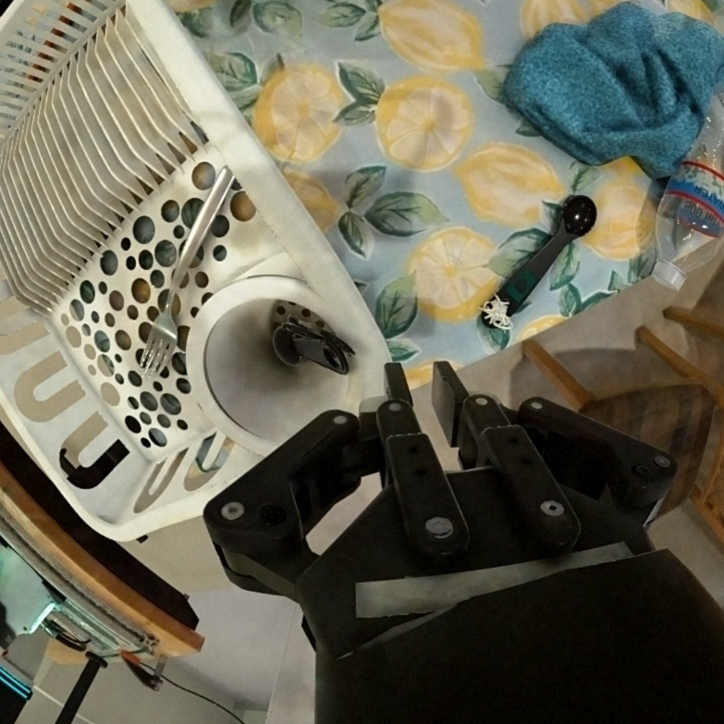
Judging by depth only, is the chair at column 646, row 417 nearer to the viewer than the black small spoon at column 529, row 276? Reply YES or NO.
NO
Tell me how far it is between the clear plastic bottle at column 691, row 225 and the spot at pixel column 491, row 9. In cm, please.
I get 23cm.
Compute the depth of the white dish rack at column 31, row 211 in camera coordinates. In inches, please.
The white dish rack at column 31, row 211 sits about 10in away.
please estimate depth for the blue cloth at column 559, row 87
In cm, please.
About 20cm from the camera.
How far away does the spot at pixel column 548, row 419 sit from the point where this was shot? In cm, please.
It's about 11cm away.
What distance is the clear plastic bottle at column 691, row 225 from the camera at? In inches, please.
8in or so.
